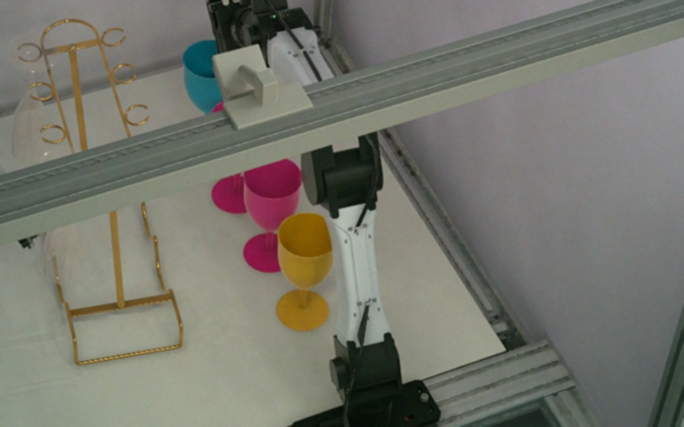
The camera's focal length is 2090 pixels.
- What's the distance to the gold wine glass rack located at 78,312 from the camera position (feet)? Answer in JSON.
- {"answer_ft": 9.5}
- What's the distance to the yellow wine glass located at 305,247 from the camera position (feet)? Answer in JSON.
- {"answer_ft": 9.7}
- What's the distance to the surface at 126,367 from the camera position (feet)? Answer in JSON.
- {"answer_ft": 9.6}
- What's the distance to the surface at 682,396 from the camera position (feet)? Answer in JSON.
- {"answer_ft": 8.6}
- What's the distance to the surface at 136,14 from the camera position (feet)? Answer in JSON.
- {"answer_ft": 10.7}
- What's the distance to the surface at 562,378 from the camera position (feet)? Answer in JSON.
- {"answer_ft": 9.7}
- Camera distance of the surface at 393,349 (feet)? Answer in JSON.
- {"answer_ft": 9.0}
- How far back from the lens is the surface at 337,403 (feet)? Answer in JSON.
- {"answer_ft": 9.5}
